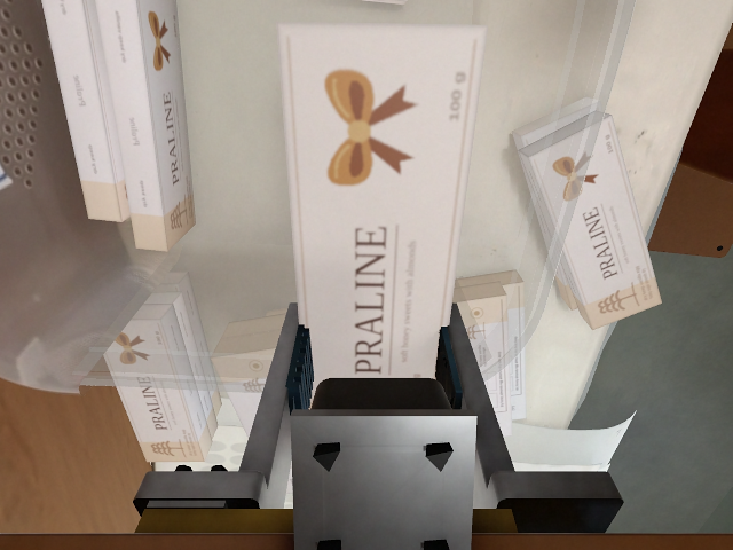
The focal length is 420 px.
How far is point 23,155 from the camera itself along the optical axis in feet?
0.784

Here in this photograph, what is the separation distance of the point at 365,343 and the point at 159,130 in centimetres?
20.2

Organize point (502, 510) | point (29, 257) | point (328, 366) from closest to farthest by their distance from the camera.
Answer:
point (502, 510) → point (328, 366) → point (29, 257)

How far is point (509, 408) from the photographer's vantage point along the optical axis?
363 millimetres

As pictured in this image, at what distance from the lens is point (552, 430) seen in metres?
0.435

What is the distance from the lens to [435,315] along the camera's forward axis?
0.142m

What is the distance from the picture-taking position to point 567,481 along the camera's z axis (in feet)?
0.295

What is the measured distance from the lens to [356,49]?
105 millimetres

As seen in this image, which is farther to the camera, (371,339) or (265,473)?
(371,339)

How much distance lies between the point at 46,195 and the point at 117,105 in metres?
0.074

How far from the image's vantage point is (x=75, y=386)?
22.0 cm

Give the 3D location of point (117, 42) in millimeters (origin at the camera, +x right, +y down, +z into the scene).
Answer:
(-135, -126, 227)

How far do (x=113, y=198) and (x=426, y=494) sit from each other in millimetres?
277

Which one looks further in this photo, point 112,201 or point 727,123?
point 727,123

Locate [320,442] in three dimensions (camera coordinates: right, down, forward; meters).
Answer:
(-0.007, 0.025, 0.061)

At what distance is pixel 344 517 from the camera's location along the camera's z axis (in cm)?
6.3

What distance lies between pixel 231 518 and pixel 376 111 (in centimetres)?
10.1
